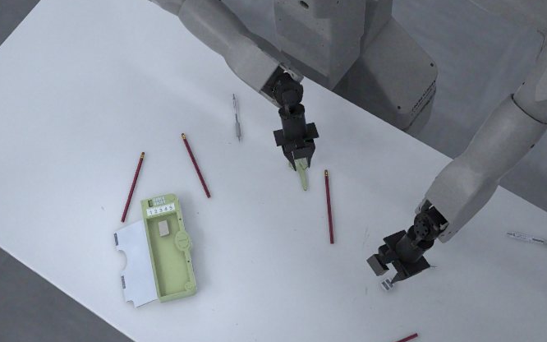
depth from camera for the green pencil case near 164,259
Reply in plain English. Somewhere near 2.12 meters.
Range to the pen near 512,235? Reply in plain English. Maybe 2.11 meters.
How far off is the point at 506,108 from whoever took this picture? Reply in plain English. I'd say 1.72 meters.
